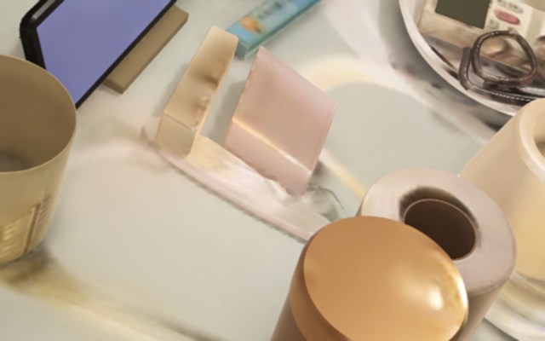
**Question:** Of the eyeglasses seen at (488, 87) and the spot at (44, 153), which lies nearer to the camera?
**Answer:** The spot at (44, 153).

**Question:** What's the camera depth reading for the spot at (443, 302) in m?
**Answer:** 0.650 meters.

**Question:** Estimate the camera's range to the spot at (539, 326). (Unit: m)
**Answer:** 0.852 meters.

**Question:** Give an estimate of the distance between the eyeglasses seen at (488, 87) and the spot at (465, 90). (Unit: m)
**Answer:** 0.019 meters.

